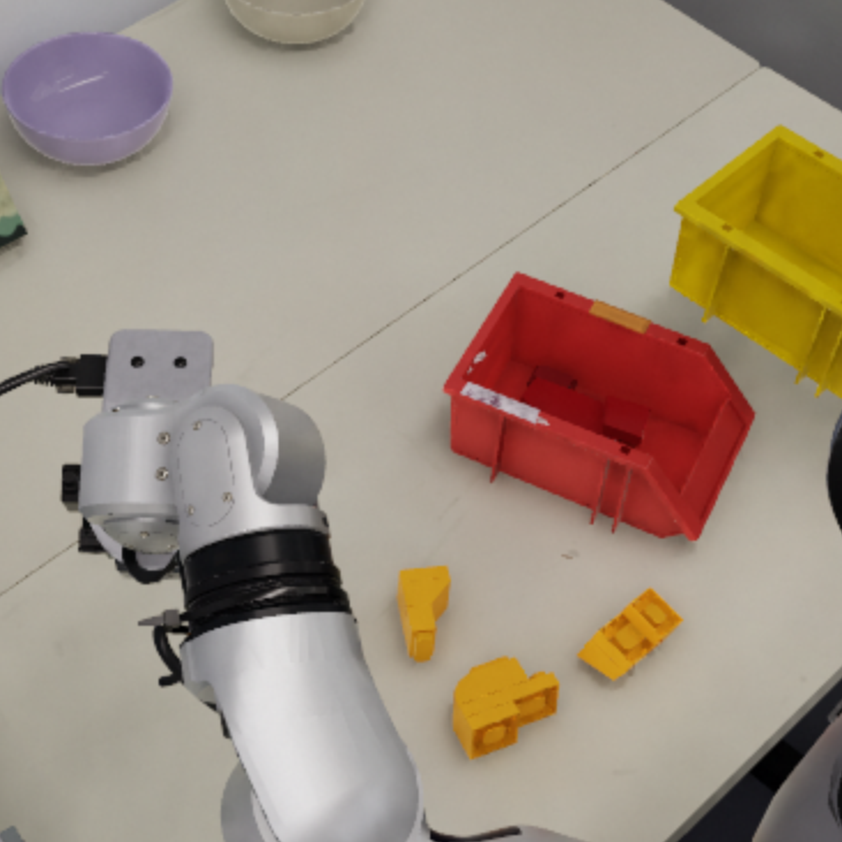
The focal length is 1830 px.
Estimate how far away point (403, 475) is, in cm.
122.6
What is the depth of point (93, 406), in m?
1.256
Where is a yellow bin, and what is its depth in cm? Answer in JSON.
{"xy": [797, 205], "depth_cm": 122.0}
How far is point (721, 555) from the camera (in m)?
1.191
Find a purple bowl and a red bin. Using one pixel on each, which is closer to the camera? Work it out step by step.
Purple bowl: pixel (79, 104), depth ≈ 146.6 cm
Red bin: pixel (654, 376), depth ≈ 124.4 cm
Depths: 124.4 < 146.6
Closer to the camera: red bin
